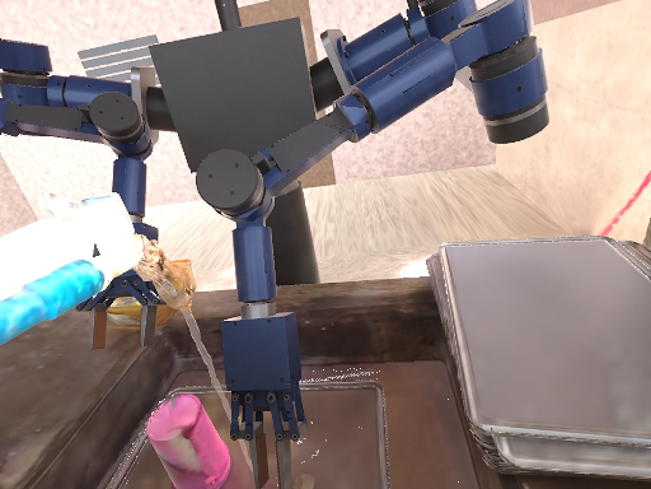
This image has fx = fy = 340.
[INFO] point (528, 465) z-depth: 0.350 m
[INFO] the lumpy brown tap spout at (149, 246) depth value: 0.285 m
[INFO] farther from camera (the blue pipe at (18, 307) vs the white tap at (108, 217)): the white tap
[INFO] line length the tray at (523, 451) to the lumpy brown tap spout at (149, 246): 0.424 m
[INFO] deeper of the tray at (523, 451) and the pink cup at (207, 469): the pink cup
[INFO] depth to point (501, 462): 0.378 m
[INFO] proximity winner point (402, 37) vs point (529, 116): point (529, 116)
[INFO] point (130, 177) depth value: 0.530 m
